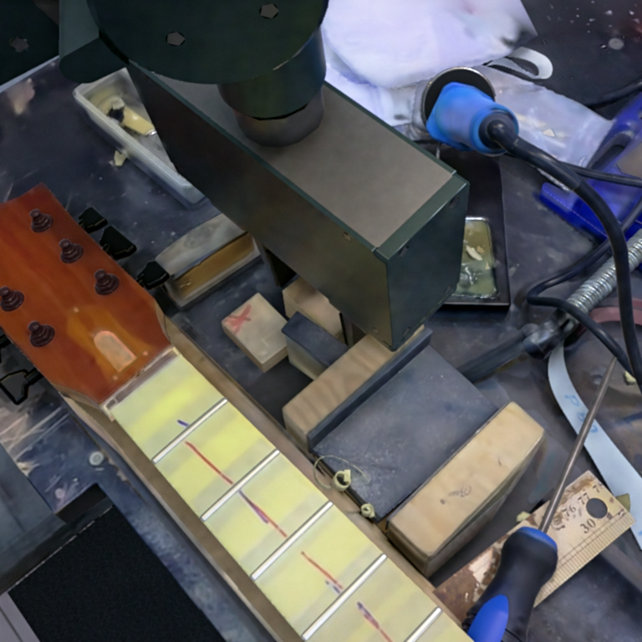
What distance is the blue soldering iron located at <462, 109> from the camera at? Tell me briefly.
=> Roughly 32.0 cm from the viewpoint.
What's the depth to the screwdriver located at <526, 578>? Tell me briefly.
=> 33.1 cm, roughly.
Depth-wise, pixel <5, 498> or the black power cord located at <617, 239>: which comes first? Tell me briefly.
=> The black power cord located at <617, 239>, by the look of it.
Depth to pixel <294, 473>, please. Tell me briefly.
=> Its depth is about 32.7 cm.
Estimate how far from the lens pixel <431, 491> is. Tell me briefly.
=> Close to 35.8 cm.
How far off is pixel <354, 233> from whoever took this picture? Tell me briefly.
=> I'd say 27.3 cm.
